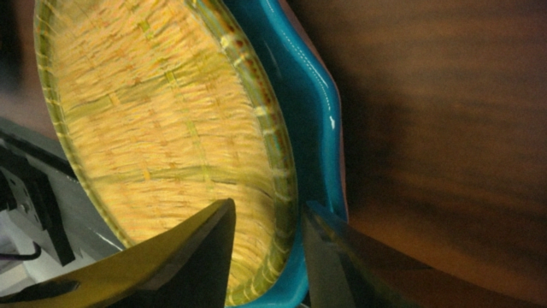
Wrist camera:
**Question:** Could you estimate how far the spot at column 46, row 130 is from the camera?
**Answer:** ~31.2 cm

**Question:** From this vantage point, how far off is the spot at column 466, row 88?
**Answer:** ~9.2 cm

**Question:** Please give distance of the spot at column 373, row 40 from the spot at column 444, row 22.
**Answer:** ~2.1 cm

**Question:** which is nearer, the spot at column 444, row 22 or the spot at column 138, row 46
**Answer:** the spot at column 444, row 22

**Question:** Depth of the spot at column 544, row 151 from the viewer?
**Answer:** ~8.7 cm

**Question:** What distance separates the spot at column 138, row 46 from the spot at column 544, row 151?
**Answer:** ~15.5 cm

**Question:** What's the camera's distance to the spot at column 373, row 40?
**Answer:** ~10.2 cm

